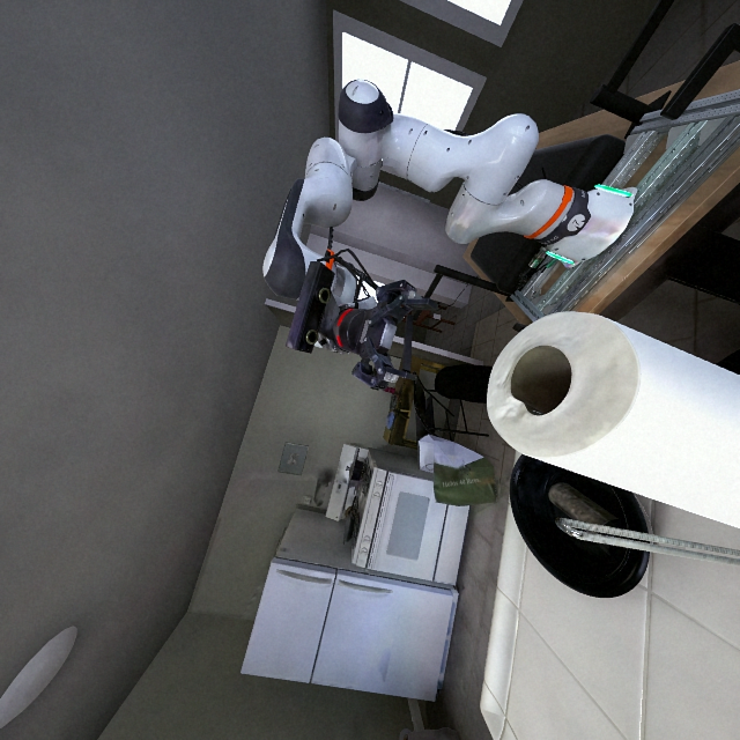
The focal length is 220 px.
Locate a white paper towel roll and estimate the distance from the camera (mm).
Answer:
(638, 433), 87 mm

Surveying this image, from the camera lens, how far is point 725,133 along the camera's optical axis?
40.1 centimetres

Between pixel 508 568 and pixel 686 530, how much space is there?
0.923 ft

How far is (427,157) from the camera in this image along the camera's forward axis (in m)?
0.51

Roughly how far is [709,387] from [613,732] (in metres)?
0.45

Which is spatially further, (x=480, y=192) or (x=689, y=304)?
(x=689, y=304)

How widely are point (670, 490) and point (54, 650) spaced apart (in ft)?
6.43

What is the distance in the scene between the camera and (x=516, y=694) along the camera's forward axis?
0.34 metres

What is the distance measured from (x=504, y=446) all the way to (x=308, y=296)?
1901mm

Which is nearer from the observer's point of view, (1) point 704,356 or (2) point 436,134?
(2) point 436,134

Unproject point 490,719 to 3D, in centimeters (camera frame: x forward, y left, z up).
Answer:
(36.8, -20.6, -59.7)

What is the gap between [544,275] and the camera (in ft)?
2.48

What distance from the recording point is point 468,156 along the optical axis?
1.570ft

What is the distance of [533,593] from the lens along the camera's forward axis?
35.9 cm

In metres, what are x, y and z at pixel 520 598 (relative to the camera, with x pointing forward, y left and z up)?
(0.377, -0.264, -0.399)

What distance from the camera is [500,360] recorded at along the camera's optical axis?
0.543ft

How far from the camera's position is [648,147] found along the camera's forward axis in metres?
0.55

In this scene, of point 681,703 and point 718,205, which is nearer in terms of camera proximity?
point 681,703

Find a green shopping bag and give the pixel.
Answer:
(450, 472)
